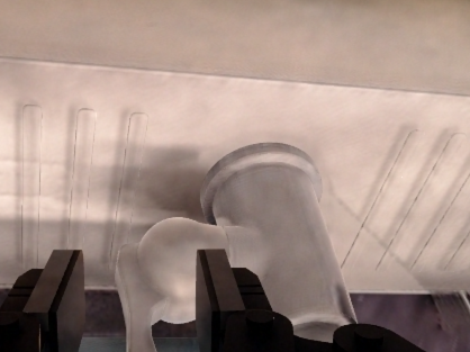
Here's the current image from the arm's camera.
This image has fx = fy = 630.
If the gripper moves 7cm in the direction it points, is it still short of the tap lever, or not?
no
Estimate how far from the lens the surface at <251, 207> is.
About 22.3cm.
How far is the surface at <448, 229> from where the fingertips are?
18.7cm away.
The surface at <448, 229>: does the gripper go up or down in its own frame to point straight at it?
Go down.
